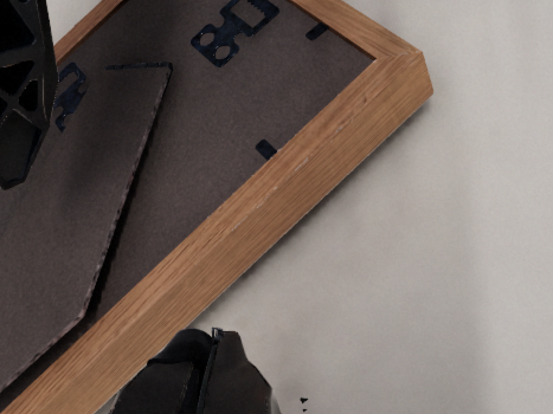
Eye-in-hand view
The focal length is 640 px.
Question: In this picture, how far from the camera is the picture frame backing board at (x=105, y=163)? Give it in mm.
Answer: 200mm

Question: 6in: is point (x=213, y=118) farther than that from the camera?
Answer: yep

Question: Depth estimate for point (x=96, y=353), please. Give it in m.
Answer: 0.177m

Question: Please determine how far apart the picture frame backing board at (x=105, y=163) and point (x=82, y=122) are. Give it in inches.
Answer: 0.9in

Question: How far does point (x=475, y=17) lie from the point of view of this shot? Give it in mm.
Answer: 214mm

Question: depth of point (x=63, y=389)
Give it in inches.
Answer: 6.9in

